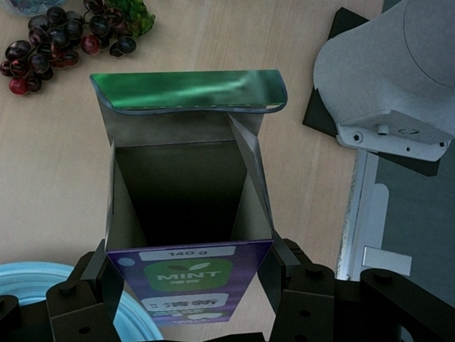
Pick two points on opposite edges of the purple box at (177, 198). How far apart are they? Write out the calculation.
Real size: about 5.0 cm
Opposite edges: (107, 200), (268, 196)
Apparent size = sqrt((268 - 107)^2 + (200 - 196)^2) = 161 px
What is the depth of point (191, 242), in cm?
23.9
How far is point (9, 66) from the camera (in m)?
0.397
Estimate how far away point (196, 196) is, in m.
0.180
